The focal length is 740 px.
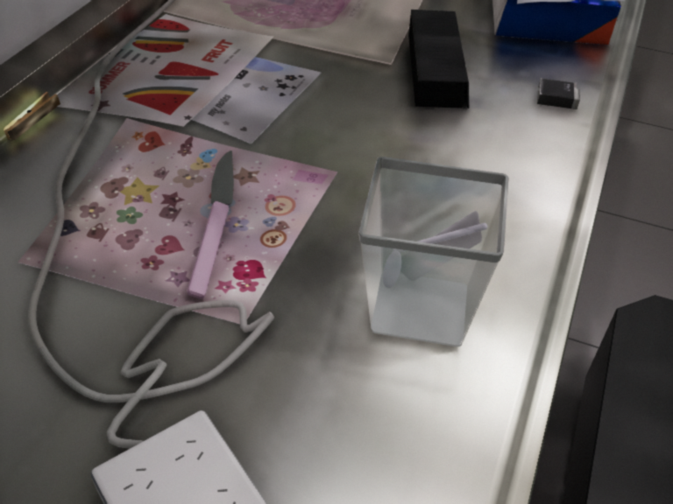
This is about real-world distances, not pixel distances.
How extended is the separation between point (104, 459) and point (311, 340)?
168mm

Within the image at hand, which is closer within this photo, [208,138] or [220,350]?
[220,350]

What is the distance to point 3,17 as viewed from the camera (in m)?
0.738

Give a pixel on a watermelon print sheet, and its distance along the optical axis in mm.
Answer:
(144, 87), 789 mm

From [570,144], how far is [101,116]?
1.574 feet

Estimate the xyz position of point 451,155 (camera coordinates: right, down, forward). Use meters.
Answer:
(0.114, -0.096, 0.728)

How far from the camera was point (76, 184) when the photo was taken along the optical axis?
2.236ft

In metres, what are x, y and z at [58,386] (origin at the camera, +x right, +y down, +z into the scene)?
(-0.198, 0.096, 0.525)

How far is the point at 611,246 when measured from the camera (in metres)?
1.797

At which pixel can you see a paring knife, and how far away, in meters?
(225,192), 0.666 meters

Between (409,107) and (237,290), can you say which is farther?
(409,107)

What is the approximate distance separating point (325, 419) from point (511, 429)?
129 mm

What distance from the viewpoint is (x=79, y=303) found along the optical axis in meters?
0.580

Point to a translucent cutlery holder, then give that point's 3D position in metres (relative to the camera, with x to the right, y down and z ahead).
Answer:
[449, 283], at (0.076, 0.021, 0.496)

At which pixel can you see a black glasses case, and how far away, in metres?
[448, 73], 0.771 metres

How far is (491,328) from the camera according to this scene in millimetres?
573

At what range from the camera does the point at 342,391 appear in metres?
0.528

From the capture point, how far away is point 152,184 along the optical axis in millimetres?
681

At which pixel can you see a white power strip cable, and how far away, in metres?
(259,329), 0.549 metres

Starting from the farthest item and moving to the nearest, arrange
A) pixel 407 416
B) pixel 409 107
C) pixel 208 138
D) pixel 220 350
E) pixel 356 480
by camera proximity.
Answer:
1. pixel 409 107
2. pixel 208 138
3. pixel 220 350
4. pixel 407 416
5. pixel 356 480

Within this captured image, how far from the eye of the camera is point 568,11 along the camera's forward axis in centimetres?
86.1

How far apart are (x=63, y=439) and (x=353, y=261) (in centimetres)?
26.3
